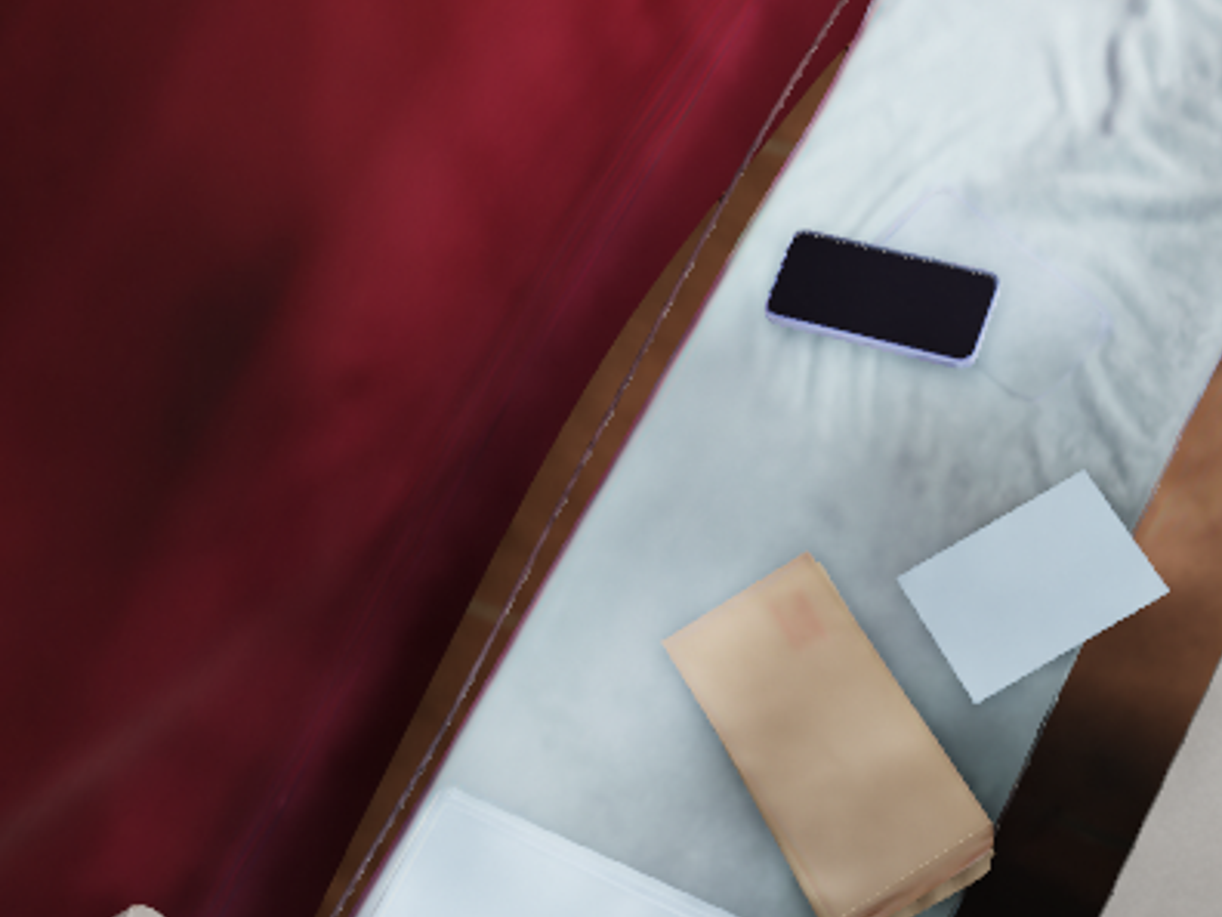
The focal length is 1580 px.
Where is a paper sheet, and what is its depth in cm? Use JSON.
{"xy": [1090, 569], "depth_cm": 106.6}
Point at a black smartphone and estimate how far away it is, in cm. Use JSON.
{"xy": [871, 291], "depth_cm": 114.5}
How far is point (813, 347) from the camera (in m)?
1.151
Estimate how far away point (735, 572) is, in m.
1.109
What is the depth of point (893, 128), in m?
1.192
